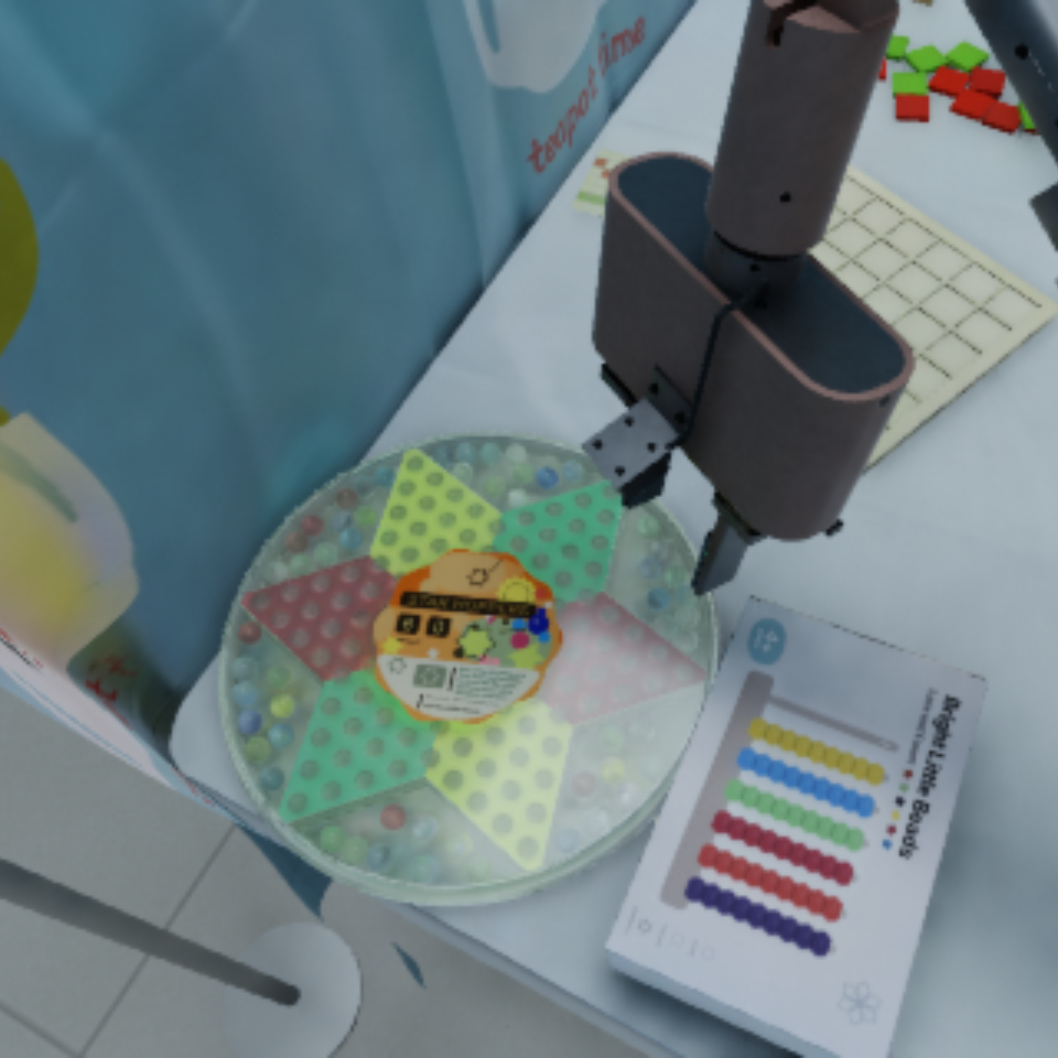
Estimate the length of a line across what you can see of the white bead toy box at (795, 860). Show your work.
Physical size ≈ 19.2 cm
Opposite edges: (737, 1025), (874, 638)
Apparent size = √((874 − 737)² + (1025 − 638)²) = 411 px
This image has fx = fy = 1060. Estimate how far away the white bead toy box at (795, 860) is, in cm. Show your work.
Depth = focal length × physical size / apparent size = 1060 × 19.2 / 411 = 49.5 cm
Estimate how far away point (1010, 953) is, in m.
0.511
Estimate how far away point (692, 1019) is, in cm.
50.5
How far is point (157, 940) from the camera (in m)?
0.868
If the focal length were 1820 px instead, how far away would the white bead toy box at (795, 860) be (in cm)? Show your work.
Depth = focal length × physical size / apparent size = 1820 × 19.2 / 411 = 85.0 cm
